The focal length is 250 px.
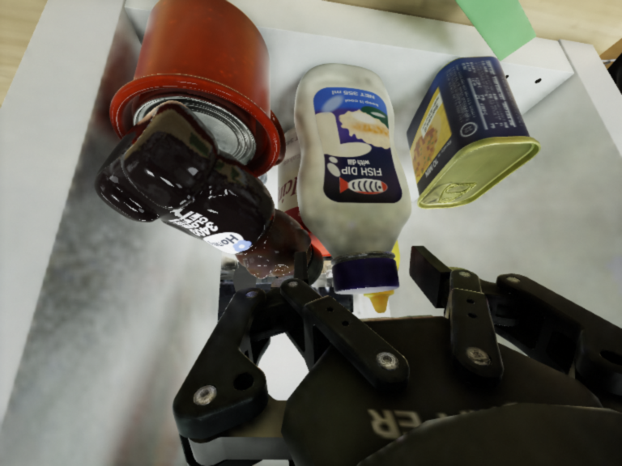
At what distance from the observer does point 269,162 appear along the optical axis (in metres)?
0.175

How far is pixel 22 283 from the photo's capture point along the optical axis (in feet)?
0.314

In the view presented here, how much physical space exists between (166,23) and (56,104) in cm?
6.8

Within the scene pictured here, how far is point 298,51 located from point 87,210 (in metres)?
0.166

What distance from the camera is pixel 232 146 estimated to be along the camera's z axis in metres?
0.164

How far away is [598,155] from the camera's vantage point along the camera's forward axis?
0.195 metres

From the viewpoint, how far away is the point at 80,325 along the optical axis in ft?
0.384

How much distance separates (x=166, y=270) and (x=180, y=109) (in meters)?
0.151

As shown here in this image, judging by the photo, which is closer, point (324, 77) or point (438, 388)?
point (438, 388)

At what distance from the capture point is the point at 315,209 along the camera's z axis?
156 millimetres

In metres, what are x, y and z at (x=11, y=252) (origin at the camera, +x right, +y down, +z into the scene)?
(-0.116, 0.007, 0.098)

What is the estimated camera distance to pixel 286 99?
22.1 centimetres

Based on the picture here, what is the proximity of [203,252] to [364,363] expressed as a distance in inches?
12.82

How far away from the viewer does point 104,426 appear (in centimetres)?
13.5

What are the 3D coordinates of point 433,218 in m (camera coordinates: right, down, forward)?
(0.186, -0.021, 0.385)

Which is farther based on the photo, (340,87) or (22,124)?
(340,87)

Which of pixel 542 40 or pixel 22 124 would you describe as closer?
pixel 22 124
